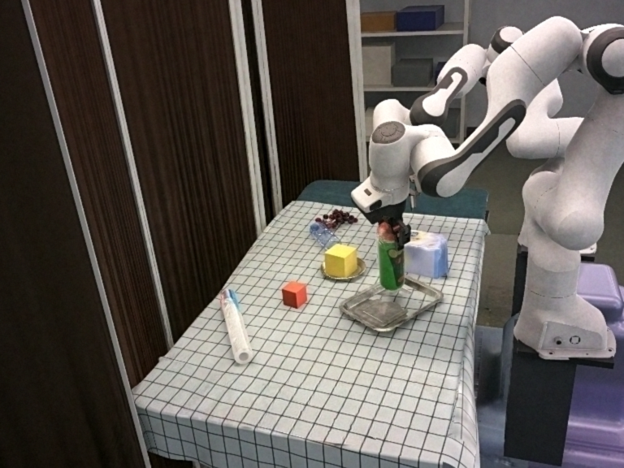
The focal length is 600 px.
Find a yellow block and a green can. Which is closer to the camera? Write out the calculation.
Yellow block: pixel (344, 263), depth ≈ 174.6 cm
Green can: pixel (396, 272), depth ≈ 155.4 cm
Compare the depths: 155.4 < 174.6
Closer to the camera: green can
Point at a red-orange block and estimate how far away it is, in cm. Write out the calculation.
Pixel: (297, 295)
Edges: (294, 281), (294, 307)
Apparent span = 307 - 281 = 26 px
Real span ≈ 7.5 cm
Distance = focal length · real span / apparent span = 600 · 7.5 / 26 = 173.1 cm
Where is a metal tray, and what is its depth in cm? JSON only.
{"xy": [379, 320], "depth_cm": 156.7}
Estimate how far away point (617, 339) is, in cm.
154.4
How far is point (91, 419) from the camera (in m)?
1.171
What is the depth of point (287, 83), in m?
2.499
